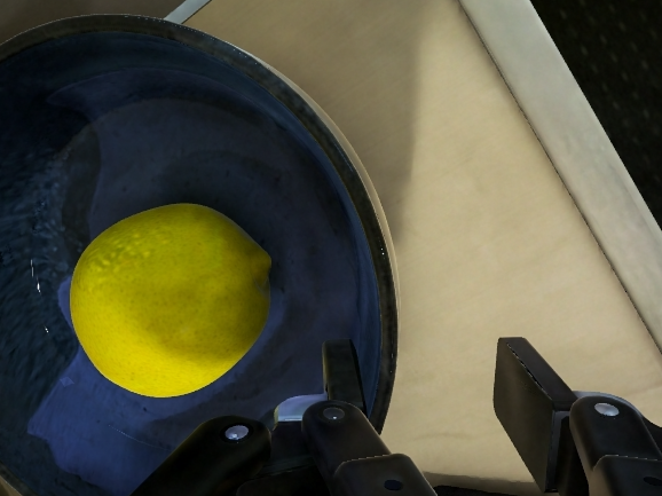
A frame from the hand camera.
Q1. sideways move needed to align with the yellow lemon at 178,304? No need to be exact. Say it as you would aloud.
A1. Left by seven centimetres

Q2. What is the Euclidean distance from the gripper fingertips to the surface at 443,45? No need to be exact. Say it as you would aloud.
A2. Twelve centimetres

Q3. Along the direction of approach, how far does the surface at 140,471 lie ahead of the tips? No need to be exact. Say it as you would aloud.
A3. Eight centimetres

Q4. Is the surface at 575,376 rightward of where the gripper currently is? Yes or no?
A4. Yes

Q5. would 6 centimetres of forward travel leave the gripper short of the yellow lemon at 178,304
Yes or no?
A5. No

